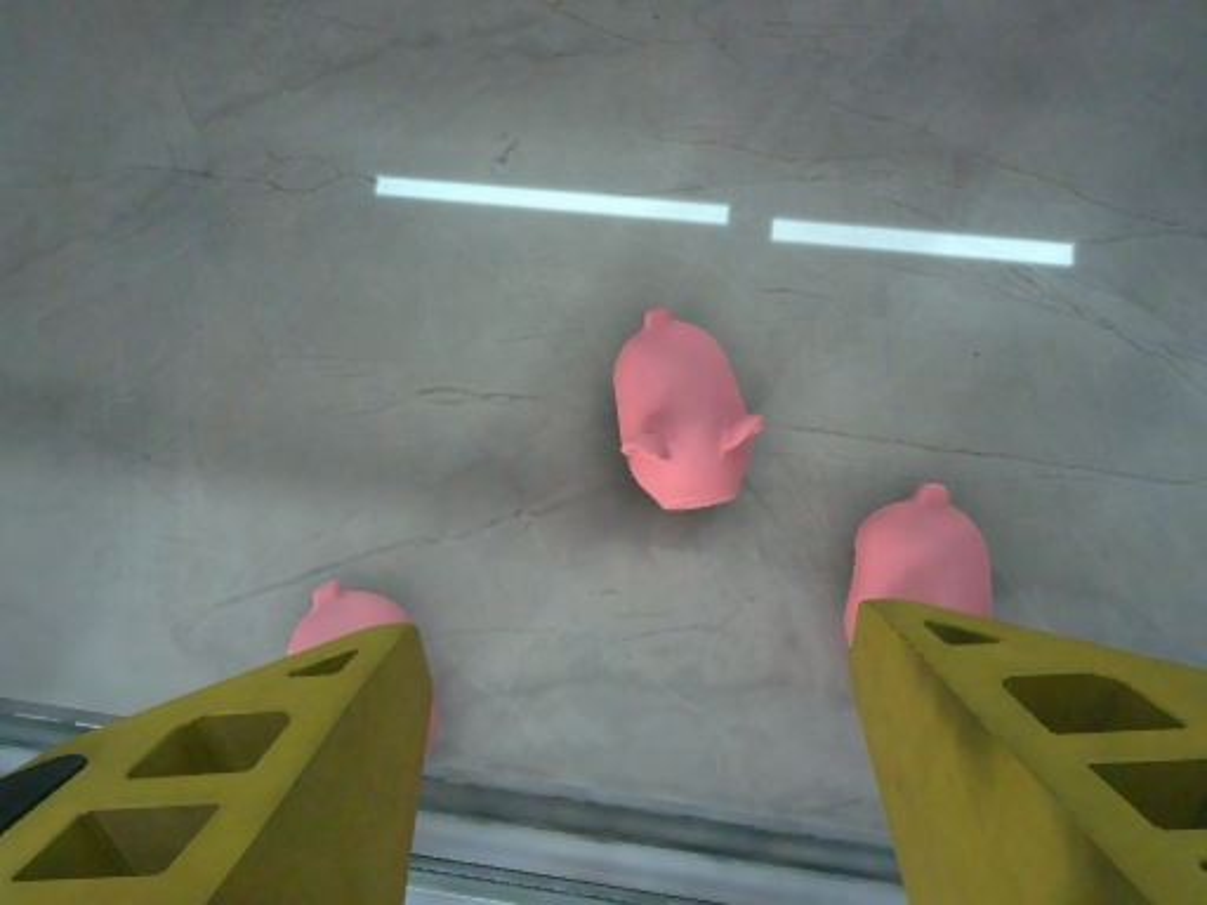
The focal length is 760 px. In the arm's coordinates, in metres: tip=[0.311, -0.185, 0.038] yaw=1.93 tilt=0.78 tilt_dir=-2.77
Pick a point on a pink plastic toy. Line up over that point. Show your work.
Pink plastic toy: pixel (691, 418)
Spot straight below the gripper: (642, 630)
Gap right in the picture ≈ 0.014 m
Gap up in the picture ≈ 0.047 m
Picture right, in the arm's axes = (cos(yaw), sin(yaw)) = (cos(1.93), sin(1.93)) = (-0.352, 0.936)
Picture up, in the arm's axes = (-sin(yaw), cos(yaw)) = (-0.936, -0.352)
Move = gap right × picture right + gap up × picture up = 0.014 × (-0.352, 0.936) + 0.047 × (-0.936, -0.352) = (-0.049, -0.003) m
New position = tip + move = (0.311, -0.185) + (-0.049, -0.003) = (0.262, -0.188) m
Distance to move = √((-0.049)² + (-0.003)²) = 0.049 m
Already lined up (within 0.02 m)? 0.049 ≥ 0.02, so no
